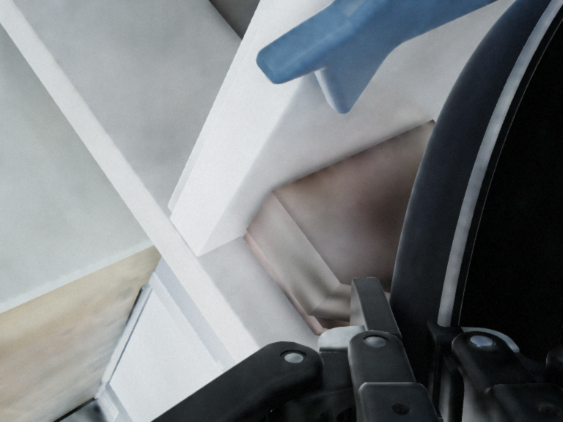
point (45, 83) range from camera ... 0.262 metres.
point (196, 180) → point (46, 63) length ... 0.105 metres.
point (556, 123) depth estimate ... 0.192 metres.
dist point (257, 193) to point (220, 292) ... 0.042 metres.
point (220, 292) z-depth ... 0.218 metres.
